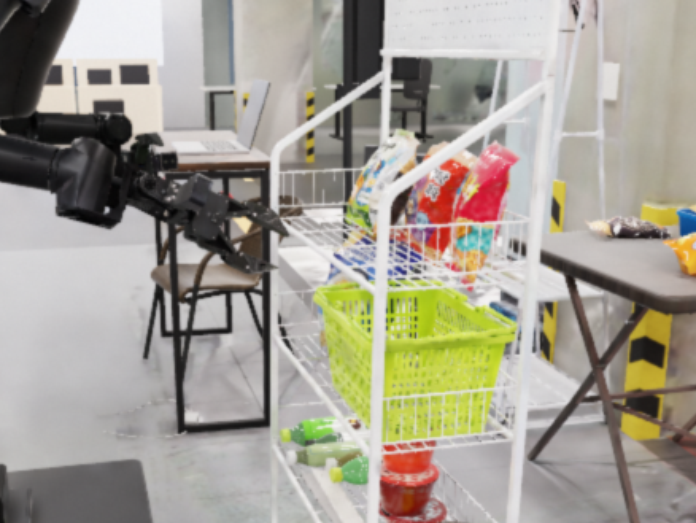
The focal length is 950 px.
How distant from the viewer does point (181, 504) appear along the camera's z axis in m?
2.665

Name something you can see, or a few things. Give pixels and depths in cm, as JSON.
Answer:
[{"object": "noodle bowl", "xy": [413, 503], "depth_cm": 167.5}, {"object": "snack rack", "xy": [523, 48], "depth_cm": 149.6}, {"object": "red snack bag", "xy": [474, 204], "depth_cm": 148.9}, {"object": "folding table", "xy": [631, 280], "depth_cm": 229.1}]

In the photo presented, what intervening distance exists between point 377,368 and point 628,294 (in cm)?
102.7

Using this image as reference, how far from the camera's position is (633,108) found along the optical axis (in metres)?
3.121

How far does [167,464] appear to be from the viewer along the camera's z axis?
2924mm

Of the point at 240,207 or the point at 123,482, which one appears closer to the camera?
the point at 240,207

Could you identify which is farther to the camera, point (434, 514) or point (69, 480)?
point (69, 480)

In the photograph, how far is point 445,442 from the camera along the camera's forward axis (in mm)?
3123

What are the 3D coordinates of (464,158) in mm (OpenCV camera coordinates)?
(200, -177, 1645)

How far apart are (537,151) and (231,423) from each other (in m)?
2.011

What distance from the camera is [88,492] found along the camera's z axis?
2.117m

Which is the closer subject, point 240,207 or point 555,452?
point 240,207

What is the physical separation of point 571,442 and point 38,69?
2.152 m

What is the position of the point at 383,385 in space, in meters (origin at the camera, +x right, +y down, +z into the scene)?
(0.057, 0.197, 1.498)

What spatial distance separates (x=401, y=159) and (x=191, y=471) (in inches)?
58.80

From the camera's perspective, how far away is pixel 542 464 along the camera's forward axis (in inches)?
116.66

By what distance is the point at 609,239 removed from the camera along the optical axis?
2.784 metres

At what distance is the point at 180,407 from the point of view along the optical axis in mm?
3147
